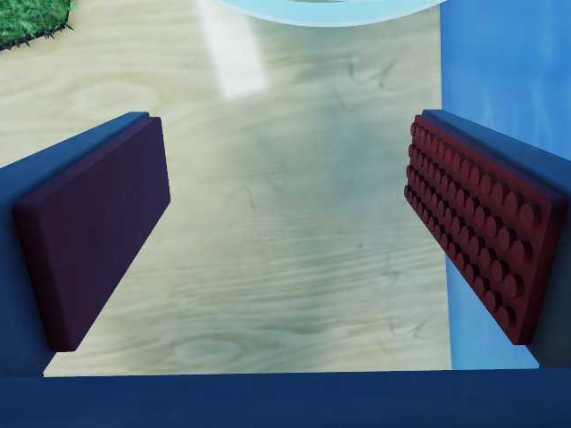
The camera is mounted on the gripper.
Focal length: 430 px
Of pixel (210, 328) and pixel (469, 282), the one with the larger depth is pixel (210, 328).
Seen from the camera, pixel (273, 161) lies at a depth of 30.4 centimeters.
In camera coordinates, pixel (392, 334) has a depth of 36.2 centimeters.
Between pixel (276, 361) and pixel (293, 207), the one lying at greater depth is pixel (276, 361).
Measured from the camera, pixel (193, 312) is 34.6 centimeters away.
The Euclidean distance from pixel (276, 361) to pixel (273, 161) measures 17.4 centimeters.
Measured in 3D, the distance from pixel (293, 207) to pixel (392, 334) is 14.2 centimeters.
